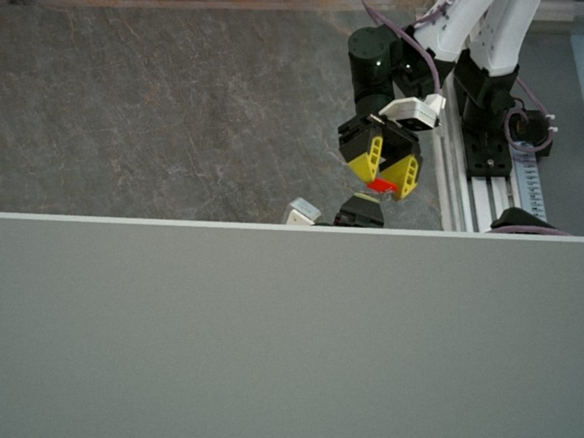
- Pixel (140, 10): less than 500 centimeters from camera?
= Yes
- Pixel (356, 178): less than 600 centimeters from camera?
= Yes
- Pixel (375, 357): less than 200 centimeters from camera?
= Yes
